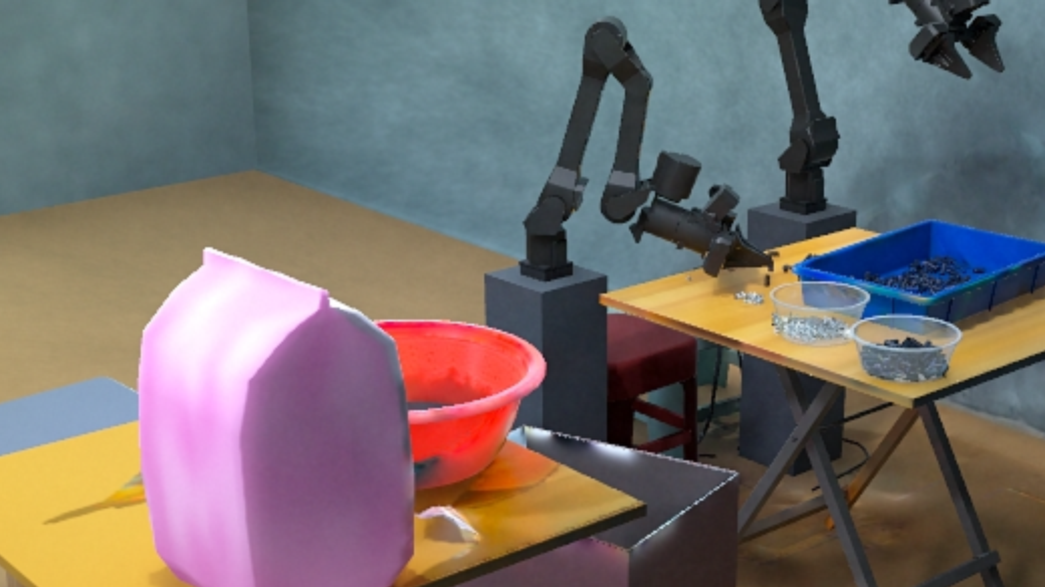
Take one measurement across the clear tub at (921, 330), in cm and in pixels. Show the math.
Real span ≈ 12.2 cm
Edge pixels: (858, 349), (954, 349)
Apparent span = 954 − 858 = 96 px
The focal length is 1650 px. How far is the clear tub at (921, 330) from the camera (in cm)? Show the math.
Distance = focal length × real span ÷ apparent span = 1650 × 12.2 ÷ 96 = 209.7 cm
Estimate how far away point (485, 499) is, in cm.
182.6
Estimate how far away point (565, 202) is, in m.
2.546
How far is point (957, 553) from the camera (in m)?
2.797
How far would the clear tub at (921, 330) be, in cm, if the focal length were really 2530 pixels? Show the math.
Distance = focal length × real span ÷ apparent span = 2530 × 12.2 ÷ 96 = 321.5 cm
